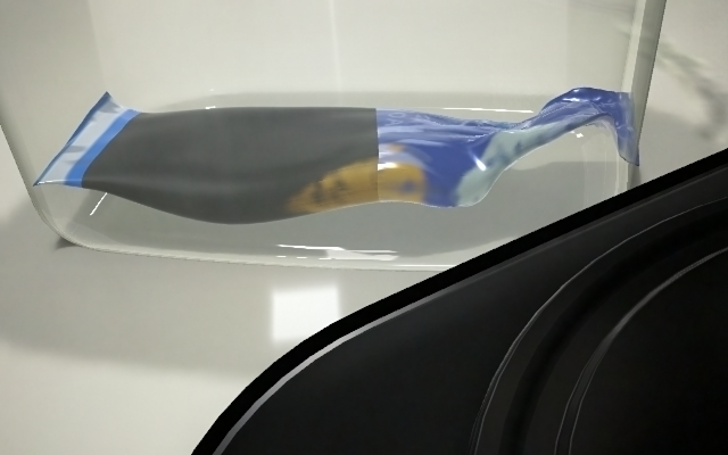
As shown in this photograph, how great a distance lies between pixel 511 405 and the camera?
79 millimetres

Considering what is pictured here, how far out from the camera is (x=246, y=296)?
0.178 meters

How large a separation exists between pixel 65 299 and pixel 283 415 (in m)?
0.111

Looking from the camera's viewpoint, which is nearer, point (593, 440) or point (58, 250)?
point (593, 440)

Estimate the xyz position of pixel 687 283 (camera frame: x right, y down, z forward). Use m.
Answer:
(0.032, 0.006, 0.093)

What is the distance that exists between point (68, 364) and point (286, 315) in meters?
0.039

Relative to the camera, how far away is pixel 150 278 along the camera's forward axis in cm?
18.6

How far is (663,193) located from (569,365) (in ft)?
0.119

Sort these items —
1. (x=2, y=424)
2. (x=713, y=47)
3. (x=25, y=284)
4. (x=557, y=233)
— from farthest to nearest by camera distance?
(x=713, y=47) > (x=25, y=284) > (x=2, y=424) > (x=557, y=233)

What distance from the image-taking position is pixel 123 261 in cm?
19.2

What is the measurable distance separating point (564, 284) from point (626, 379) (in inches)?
0.57

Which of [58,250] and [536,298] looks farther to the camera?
[58,250]

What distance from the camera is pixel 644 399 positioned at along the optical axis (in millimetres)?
80

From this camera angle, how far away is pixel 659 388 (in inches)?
3.17

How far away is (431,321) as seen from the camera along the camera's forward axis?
0.093 m

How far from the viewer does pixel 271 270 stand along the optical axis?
0.608 ft

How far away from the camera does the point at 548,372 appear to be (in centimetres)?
8.4

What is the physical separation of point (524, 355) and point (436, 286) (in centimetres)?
1.6

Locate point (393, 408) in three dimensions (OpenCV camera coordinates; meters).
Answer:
(0.003, 0.016, 0.082)

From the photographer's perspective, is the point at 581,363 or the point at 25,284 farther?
the point at 25,284

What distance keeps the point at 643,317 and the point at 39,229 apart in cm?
15.3

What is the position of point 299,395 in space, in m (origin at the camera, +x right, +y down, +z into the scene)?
(-0.006, 0.015, 0.085)

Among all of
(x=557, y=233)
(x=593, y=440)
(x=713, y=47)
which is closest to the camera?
(x=593, y=440)
